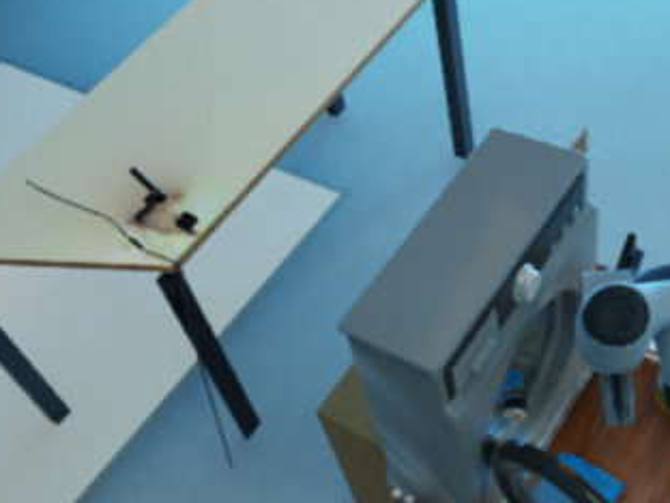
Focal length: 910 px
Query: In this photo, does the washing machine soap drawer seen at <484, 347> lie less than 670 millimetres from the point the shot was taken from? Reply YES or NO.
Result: NO
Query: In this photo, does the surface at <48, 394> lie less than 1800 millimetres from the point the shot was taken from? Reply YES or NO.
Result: NO
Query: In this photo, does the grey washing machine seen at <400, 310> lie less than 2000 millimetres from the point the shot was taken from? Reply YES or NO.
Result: YES
